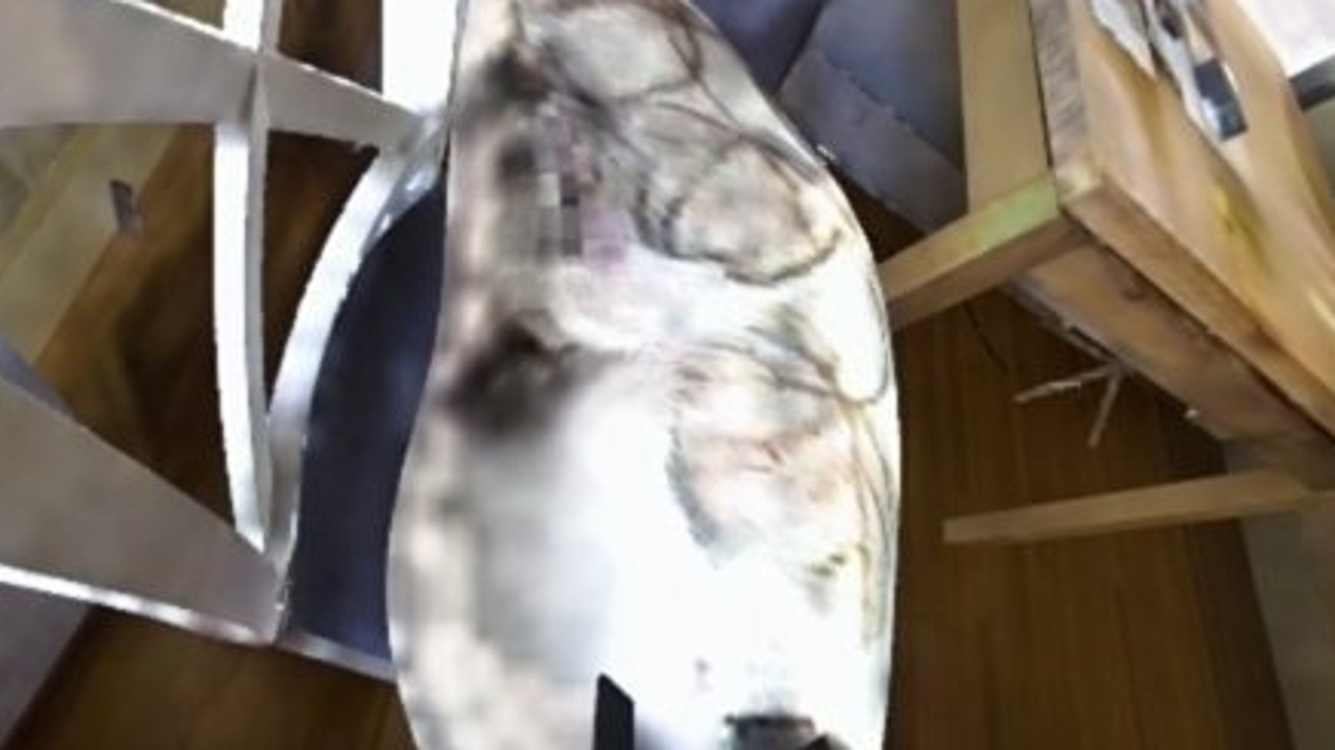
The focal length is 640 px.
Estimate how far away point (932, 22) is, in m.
1.332
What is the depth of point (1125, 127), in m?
0.587
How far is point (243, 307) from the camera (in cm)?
25.4
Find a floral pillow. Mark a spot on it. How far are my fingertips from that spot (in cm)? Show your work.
Where the fingertips would meet: pixel (703, 699), depth ≈ 12.3 cm
Floral pillow: pixel (580, 509), depth ≈ 13.6 cm
Ahead = object depth − fingertip depth = 13.6 − 12.3 = 1.3 cm
Right of the fingertips ≈ -2.5 cm
Down from the fingertips ≈ -3.3 cm
Straight-line distance = √(ahead² + right² + down²) = √(1.3² + (-2.5)² + (-3.3)²) = 4.3 cm
